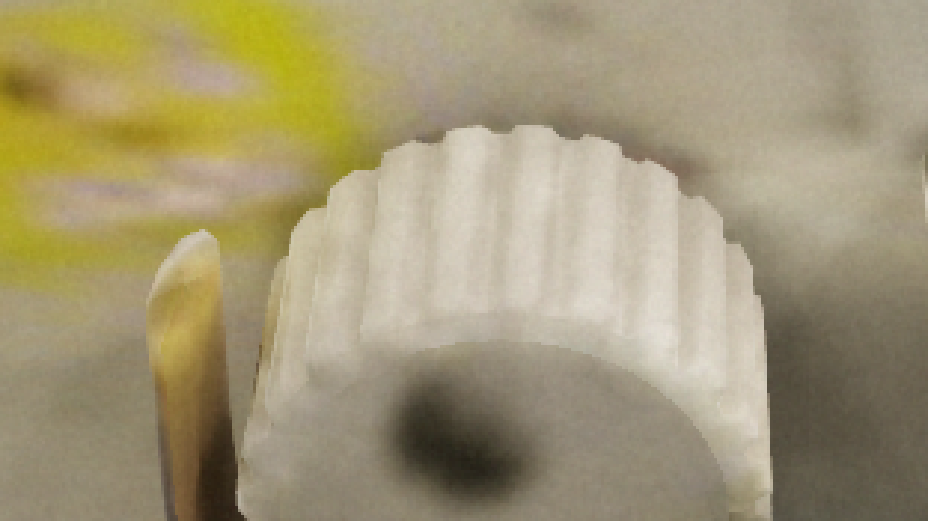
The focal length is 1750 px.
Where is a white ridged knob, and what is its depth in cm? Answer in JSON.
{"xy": [435, 340], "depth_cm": 11.8}
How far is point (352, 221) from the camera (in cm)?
13.1
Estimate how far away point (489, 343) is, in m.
0.119
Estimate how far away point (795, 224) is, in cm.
14.4
